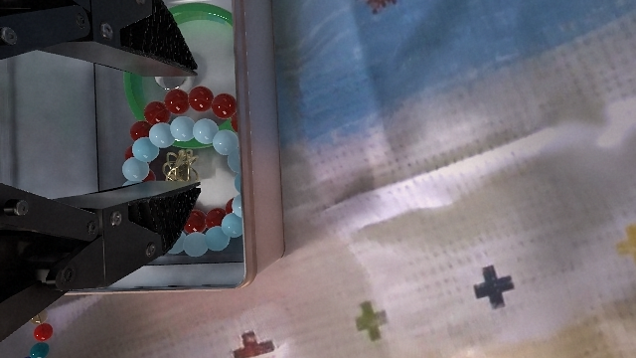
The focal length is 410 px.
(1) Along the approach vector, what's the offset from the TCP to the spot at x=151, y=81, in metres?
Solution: Approximately 0.030 metres.
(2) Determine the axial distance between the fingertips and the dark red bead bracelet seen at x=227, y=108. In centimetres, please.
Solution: 0.8 centimetres.
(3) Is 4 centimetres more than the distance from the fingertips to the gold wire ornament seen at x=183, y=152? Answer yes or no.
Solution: yes
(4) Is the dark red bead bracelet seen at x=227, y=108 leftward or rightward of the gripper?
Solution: Hmm, right.
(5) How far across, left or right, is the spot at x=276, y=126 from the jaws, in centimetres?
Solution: 4.2 centimetres to the right, roughly.
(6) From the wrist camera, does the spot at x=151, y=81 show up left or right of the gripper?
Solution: For the spot at x=151, y=81, it's left.
